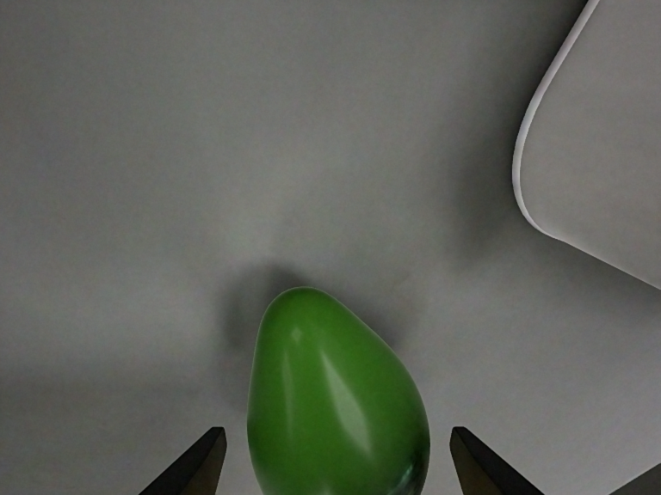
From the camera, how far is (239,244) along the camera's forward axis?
0.329 ft

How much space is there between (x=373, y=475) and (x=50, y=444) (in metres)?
0.14

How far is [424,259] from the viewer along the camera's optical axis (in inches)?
4.68

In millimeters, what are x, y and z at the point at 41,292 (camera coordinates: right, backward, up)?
(-86, -95, -14)

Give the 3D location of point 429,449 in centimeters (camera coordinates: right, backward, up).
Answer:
(3.0, -9.7, -6.2)

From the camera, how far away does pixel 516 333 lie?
0.15 m

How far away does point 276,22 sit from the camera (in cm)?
7.4

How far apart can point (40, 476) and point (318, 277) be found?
0.495 ft

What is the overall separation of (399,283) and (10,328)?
0.13 metres

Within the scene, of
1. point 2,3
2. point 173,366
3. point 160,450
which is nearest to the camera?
point 2,3

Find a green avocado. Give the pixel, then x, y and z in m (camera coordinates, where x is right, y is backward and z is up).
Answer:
(349, 386), at (0.005, -0.079, -0.035)

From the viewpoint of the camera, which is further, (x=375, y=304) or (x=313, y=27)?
(x=375, y=304)

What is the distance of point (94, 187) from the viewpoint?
8.4 cm

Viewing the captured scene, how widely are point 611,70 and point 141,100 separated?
0.11 metres

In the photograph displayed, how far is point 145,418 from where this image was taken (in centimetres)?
13.2

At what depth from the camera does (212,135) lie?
0.08m

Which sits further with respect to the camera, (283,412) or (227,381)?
(227,381)

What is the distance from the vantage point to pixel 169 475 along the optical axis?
0.09 metres
